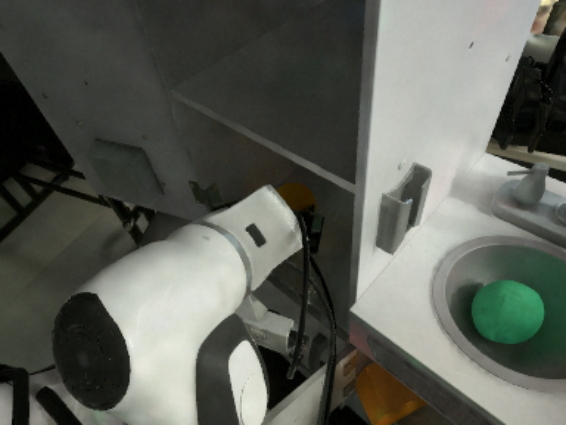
Question: the green ball located at (501, 304) further from lens than the spot at pixel (28, 287)
Answer: nope

Question: Kindly provide the distance between the spot at pixel (83, 5) and the green ball located at (501, 304).
Answer: 0.506m

Question: Of the spot at pixel (273, 16) and the spot at pixel (353, 257), which lies nearer to the camera?
Answer: the spot at pixel (353, 257)

Question: I'd like to know which is nearer the camera: the spot at pixel (238, 303) or the spot at pixel (470, 328).
Answer: the spot at pixel (238, 303)

Question: Depth to the spot at pixel (83, 5), please.
Answer: 0.378m

Question: Please tell me the depth of the spot at pixel (183, 281) as seen from the camera.
Answer: 0.265m

Question: What's the spatial distance between the spot at pixel (353, 257) and the spot at pixel (238, 303)?
Answer: 0.109m

